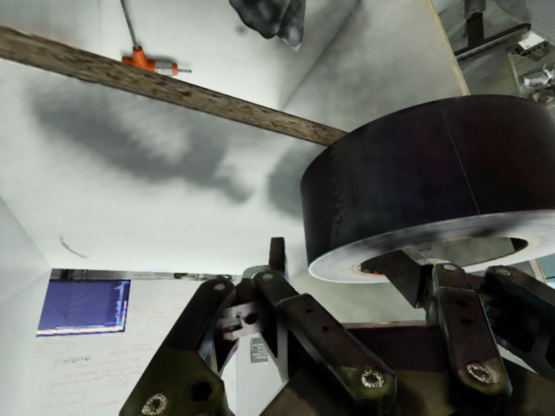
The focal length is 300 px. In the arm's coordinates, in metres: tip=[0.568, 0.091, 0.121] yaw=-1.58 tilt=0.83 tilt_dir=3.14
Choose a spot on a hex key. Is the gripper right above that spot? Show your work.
Hex key: pixel (152, 66)
Spot straight below the gripper: (323, 192)
Gap right in the image ≈ -0.189 m
Gap up in the image ≈ -0.150 m, after correcting for the viewing angle (in raw pixels, the point is above the landing spot)
Image right, in the arm's axes = (cos(yaw), sin(yaw)) = (cos(-1.58), sin(-1.58)) = (-0.009, -1.000)
Image up, in the arm's axes = (-sin(yaw), cos(yaw)) = (1.000, -0.009)
Move = gap right × image right + gap up × image up = -0.189 × (-0.009, -1.000) + (-0.150) × (1.000, -0.009) = (-0.148, 0.190) m
Target = tip + move = (0.568, 0.091) + (-0.148, 0.190) = (0.420, 0.281) m
Length of the move = √((-0.148)² + 0.190²) = 0.241 m
Lined up (within 0.02 m)? 0.241 ≥ 0.02, so no
